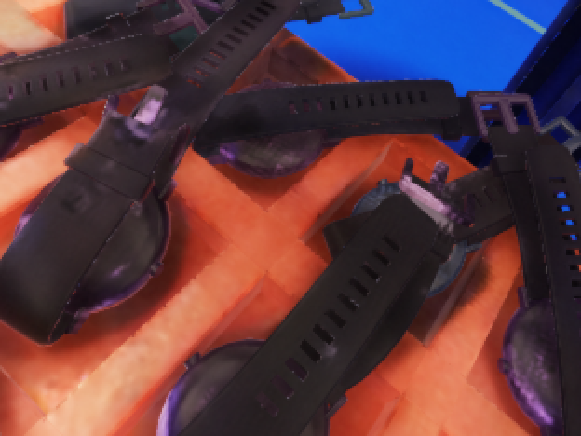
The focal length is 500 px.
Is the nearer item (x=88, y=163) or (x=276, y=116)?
(x=88, y=163)

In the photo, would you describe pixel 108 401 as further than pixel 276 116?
No

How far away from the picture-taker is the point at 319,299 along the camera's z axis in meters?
0.147

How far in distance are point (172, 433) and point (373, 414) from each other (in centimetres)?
5.9

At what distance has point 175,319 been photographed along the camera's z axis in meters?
0.156

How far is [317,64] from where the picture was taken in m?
0.212

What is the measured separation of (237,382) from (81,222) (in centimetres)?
6.3

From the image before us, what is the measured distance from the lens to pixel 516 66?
4.584 feet

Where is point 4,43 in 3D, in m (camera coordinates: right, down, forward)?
(-0.102, -0.065, 0.191)

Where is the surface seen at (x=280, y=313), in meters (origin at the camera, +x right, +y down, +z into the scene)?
(-0.002, 0.030, 0.176)

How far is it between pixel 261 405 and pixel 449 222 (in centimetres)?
7.9

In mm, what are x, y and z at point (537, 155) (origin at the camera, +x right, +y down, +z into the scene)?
(93, -23, 177)

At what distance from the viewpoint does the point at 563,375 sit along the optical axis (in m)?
0.159

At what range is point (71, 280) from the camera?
15.3 centimetres

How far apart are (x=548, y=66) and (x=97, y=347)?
1.235 ft

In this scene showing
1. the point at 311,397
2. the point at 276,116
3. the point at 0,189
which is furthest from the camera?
the point at 276,116

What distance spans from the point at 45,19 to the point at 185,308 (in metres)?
0.135

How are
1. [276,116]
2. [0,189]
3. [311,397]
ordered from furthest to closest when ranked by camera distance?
[276,116]
[0,189]
[311,397]

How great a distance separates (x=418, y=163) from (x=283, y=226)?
0.064 metres

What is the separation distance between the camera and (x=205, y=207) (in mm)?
173

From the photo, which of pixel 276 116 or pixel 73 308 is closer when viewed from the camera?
pixel 73 308

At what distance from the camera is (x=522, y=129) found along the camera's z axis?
190 mm

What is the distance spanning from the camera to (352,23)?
53.60 inches
